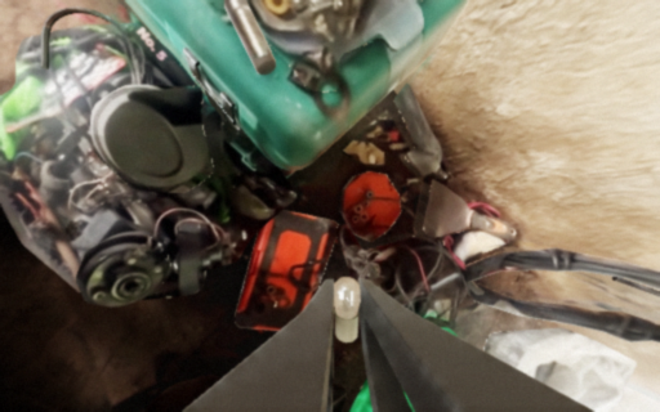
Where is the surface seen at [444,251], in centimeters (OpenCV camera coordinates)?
(18.1, 7.3, 33.1)

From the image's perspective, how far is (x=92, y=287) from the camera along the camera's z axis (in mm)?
181

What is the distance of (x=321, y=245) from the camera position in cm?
27.2

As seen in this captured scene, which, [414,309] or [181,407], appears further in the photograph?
[414,309]

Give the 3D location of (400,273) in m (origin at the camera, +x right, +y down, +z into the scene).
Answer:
(0.102, 0.098, 0.302)

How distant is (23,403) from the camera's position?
0.229 meters

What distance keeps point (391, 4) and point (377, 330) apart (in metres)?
0.182

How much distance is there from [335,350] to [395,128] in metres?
0.381

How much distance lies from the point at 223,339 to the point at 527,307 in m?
0.503

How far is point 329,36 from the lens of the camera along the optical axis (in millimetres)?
121

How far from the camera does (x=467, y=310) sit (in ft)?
1.297

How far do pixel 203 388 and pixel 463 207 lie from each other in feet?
1.339

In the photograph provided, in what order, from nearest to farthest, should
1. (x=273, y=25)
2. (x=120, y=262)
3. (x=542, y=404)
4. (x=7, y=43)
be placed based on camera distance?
(x=542, y=404) < (x=273, y=25) < (x=120, y=262) < (x=7, y=43)

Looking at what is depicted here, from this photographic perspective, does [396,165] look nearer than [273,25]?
No

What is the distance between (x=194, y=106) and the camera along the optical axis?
0.549 feet

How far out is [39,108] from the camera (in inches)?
7.64

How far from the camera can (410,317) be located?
47mm
